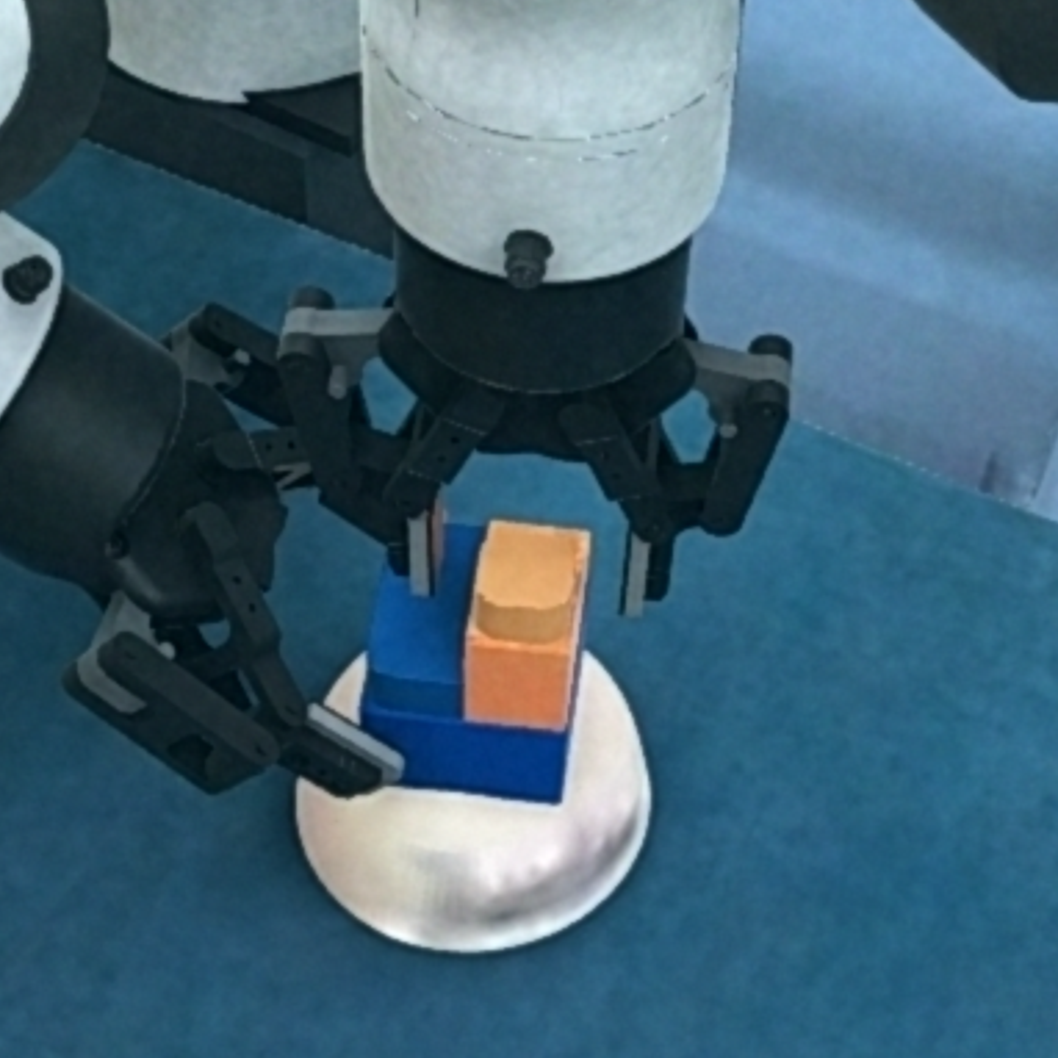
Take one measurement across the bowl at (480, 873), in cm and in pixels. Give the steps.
Physical size ≈ 10.8 cm
Opposite edges: (335, 896), (643, 758)
Size in the image = √((643 - 335)² + (896 - 758)²) = 338 px
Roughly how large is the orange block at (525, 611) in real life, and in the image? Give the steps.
Physical size ≈ 6.3 cm
Opposite edges: (510, 725), (537, 526)
Size in the image = √((537 - 510)² + (725 - 526)²) = 201 px
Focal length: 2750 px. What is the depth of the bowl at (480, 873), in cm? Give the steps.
Distance = focal length × physical size / size in the image = 2750 × 10.8 / 338 = 87.9 cm
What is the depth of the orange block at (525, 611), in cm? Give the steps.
Distance = focal length × physical size / size in the image = 2750 × 6.3 / 201 = 86.2 cm
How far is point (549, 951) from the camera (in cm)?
88.5
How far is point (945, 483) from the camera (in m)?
1.024
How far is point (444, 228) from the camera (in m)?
0.642
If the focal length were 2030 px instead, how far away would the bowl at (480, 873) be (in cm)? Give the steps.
Distance = focal length × physical size / size in the image = 2030 × 10.8 / 338 = 64.9 cm
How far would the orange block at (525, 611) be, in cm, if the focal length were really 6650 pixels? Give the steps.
Distance = focal length × physical size / size in the image = 6650 × 6.3 / 201 = 208.4 cm
